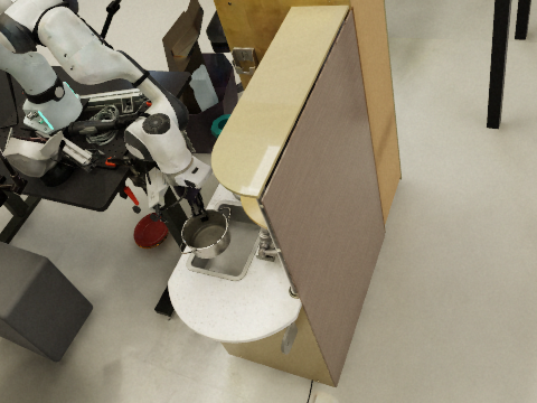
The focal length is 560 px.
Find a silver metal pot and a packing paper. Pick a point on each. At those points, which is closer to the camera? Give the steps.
Silver metal pot: pixel (192, 231), depth ≈ 156.4 cm
Packing paper: pixel (205, 91), depth ≈ 242.1 cm
Comparison: 156.4 < 242.1
Answer: silver metal pot
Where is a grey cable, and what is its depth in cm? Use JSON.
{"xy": [99, 115], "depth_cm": 186.7}
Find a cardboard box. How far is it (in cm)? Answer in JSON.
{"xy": [176, 45], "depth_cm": 236.1}
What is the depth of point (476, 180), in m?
2.137
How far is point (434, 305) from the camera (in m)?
1.883
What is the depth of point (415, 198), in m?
2.170
